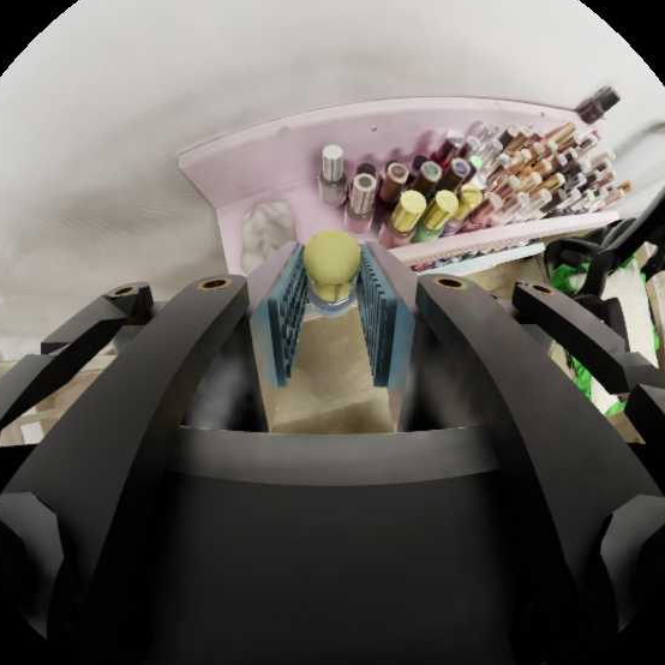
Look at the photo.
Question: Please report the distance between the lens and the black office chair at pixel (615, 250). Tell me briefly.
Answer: About 366 millimeters.

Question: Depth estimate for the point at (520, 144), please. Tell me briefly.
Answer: Roughly 227 millimeters.

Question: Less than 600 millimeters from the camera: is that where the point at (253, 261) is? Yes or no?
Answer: yes

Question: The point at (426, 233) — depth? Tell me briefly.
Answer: It's about 239 millimeters away.

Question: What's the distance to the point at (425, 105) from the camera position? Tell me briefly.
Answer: The camera is 191 millimeters from the point at (425, 105).

